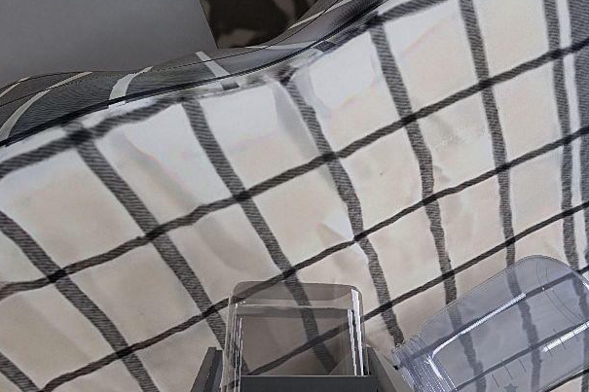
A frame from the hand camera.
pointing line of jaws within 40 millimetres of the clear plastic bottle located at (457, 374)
No
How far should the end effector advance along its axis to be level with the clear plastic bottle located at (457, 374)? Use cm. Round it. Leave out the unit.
5
